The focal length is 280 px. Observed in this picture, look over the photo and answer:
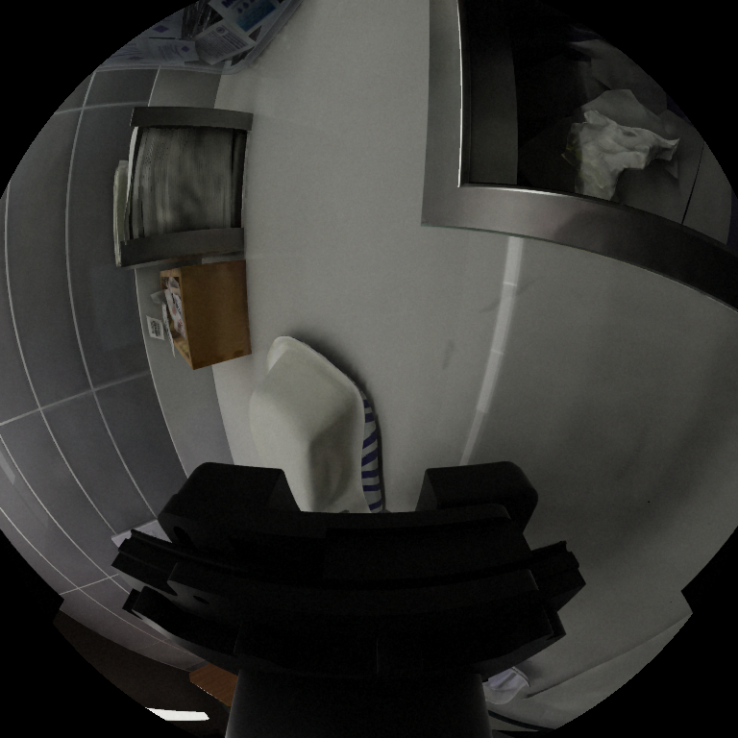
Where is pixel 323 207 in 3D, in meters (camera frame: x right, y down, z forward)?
(-0.026, -0.091, 0.137)

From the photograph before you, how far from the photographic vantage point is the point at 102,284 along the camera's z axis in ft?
0.778

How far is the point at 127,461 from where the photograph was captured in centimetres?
32.3

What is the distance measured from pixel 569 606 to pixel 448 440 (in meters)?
0.128

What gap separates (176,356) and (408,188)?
0.389m

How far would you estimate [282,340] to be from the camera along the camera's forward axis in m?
0.187

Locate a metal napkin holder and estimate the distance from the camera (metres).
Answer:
(162, 254), 0.166 metres

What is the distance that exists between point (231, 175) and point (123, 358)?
297 mm

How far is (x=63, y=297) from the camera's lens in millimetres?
196

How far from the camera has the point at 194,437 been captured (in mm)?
400

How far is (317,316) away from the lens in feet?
0.542

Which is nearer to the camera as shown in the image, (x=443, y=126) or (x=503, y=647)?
(x=503, y=647)

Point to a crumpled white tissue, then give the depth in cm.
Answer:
(594, 158), 12.1 cm

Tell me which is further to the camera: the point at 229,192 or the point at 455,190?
the point at 229,192

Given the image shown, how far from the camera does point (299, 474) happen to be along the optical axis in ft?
0.528

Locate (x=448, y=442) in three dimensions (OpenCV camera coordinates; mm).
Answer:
(36, 34, 122)

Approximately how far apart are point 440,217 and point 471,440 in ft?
0.303

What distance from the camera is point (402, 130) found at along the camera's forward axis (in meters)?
0.091

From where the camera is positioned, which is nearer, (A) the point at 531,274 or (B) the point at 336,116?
(A) the point at 531,274
